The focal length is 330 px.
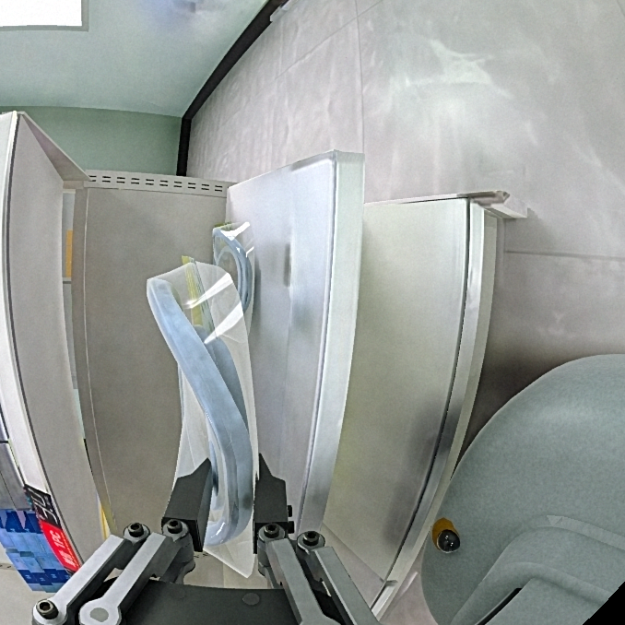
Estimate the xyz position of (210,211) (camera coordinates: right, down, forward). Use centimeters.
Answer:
(-18.1, -18.0, 55.2)

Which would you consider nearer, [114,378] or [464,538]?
[464,538]

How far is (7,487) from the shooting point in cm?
17.6

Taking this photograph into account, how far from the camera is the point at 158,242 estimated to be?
1.672 feet

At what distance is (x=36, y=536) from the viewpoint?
0.207 metres

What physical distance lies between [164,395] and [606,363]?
714 mm

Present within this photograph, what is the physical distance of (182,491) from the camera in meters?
0.112

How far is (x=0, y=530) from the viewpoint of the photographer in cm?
18.4

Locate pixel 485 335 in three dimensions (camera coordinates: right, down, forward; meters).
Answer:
(0.352, 0.054, 0.613)

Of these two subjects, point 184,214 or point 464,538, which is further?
point 184,214

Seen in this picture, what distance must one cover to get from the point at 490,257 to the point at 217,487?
2.029ft

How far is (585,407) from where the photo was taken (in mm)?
270

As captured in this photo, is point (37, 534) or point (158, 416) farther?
point (158, 416)

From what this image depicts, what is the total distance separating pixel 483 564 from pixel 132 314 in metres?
0.682

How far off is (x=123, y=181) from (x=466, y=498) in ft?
2.335

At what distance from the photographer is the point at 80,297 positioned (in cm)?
44.8

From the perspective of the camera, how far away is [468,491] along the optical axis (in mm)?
378

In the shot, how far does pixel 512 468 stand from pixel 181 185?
653 millimetres

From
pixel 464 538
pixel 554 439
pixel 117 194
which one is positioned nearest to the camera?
pixel 554 439

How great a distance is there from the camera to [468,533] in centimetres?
36.5

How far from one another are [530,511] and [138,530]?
1.382ft

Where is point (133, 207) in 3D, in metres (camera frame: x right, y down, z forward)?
(-0.297, -0.171, 0.472)

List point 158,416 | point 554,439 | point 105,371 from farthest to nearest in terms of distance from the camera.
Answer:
1. point 158,416
2. point 105,371
3. point 554,439
